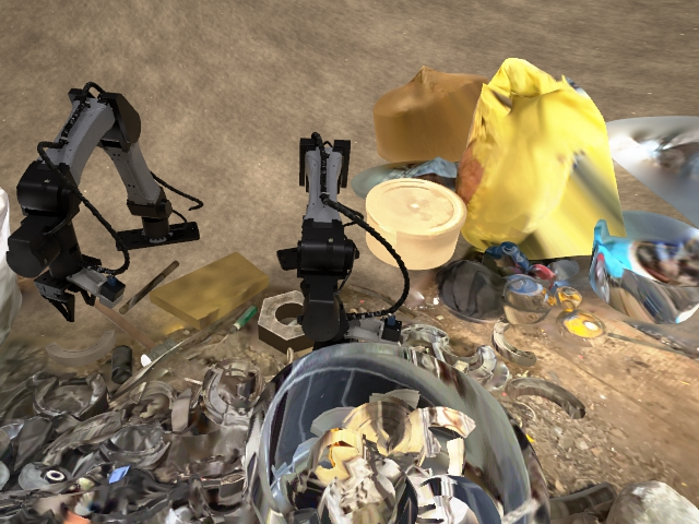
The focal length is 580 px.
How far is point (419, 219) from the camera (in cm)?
142.2
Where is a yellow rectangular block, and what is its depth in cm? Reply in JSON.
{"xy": [221, 289], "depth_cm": 129.4}
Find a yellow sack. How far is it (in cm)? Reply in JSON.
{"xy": [523, 116], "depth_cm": 135.1}
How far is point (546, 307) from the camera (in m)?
1.320
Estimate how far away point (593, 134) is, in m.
1.276
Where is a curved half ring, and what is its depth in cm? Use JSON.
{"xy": [497, 341], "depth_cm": 123.6}
